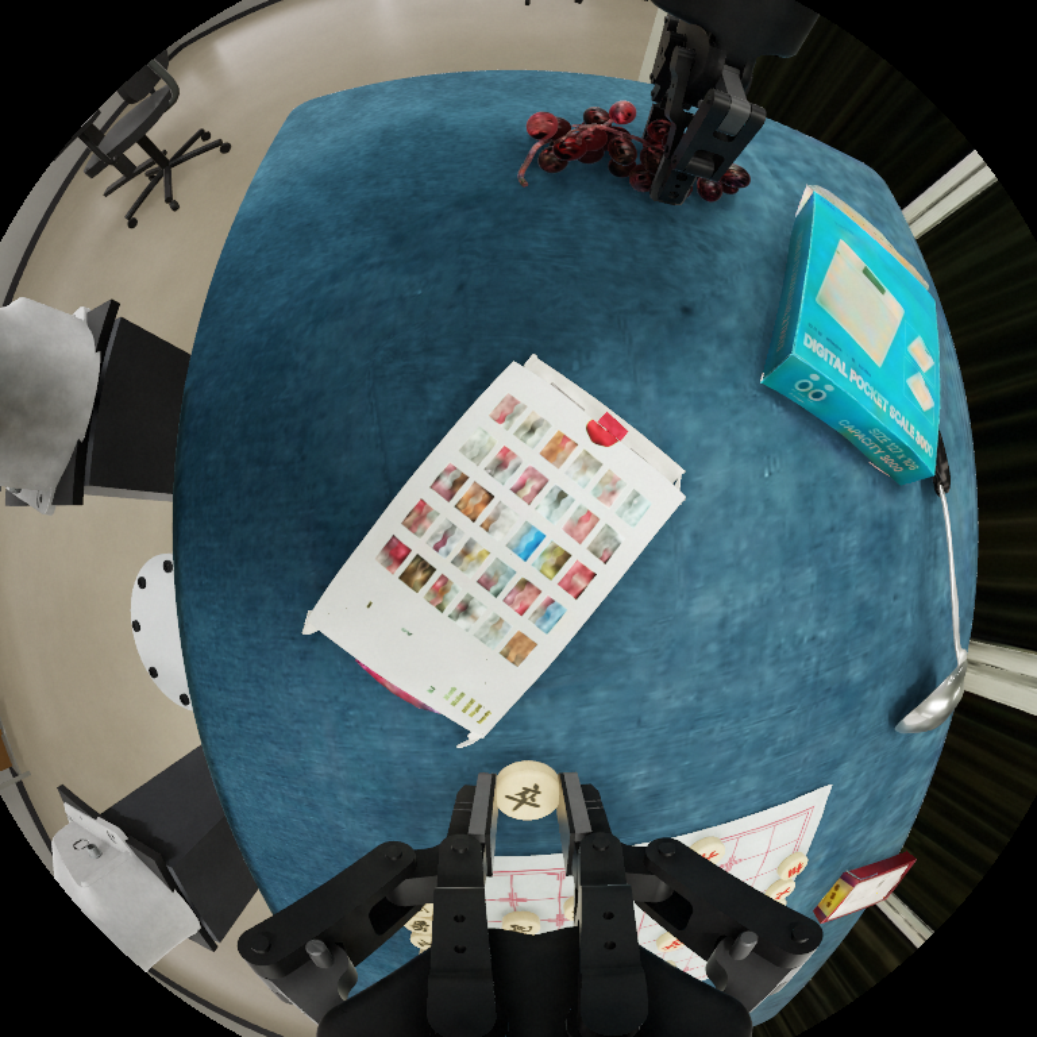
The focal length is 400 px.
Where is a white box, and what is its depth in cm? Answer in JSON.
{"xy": [447, 547], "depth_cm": 16.3}
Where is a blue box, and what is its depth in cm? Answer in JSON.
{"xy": [864, 317], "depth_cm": 15.4}
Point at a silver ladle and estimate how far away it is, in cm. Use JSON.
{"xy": [922, 723], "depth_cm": 15.2}
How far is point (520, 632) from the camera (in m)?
0.163
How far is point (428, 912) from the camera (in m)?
0.166
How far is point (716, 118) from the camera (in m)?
0.093
